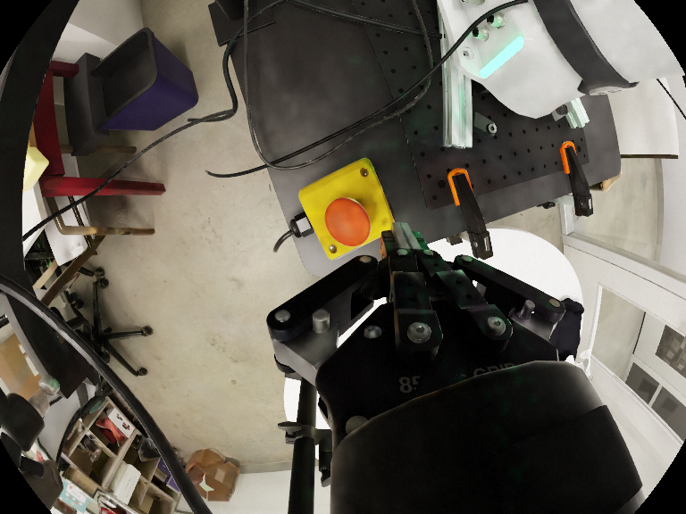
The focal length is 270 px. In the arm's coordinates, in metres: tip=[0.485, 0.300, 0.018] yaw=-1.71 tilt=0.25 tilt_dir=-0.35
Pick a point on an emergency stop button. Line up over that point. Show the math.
Emergency stop button: pixel (343, 222)
Going straight down, the gripper lands at: (375, 218)
Error right in the image ~ -0.032 m
Error up in the image ~ 0.004 m
Image right, in the arm's axes = (cos(yaw), sin(yaw)) = (cos(-1.71), sin(-1.71)) = (-0.139, -0.990)
Image up, in the arm's axes = (-sin(yaw), cos(yaw)) = (0.990, -0.139)
Move = error right * image right + error up * image up = -0.032 * (-0.139, -0.990) + 0.004 * (0.990, -0.139) = (0.008, 0.031) m
Goal = tip + move = (0.485, 0.300) + (0.008, 0.031) = (0.493, 0.331) m
Distance to move = sqrt(0.008**2 + 0.031**2) = 0.032 m
Lined up to begin with (within 0.02 m)? 0.032 >= 0.02, so no
